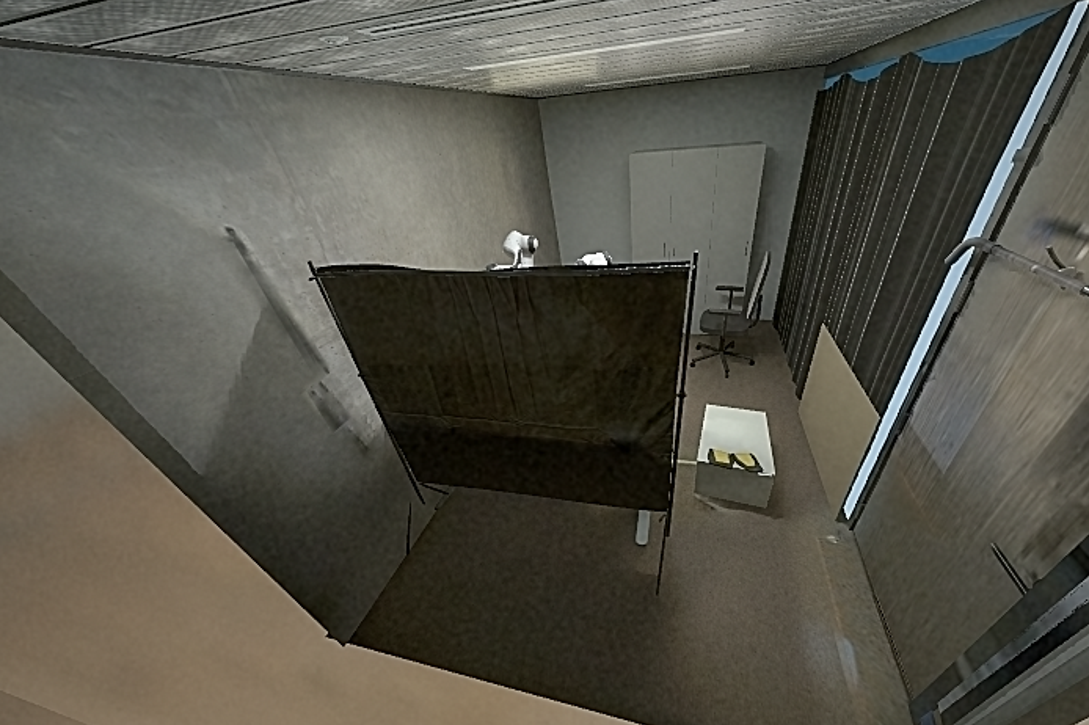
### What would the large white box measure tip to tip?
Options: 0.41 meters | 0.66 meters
0.66 meters

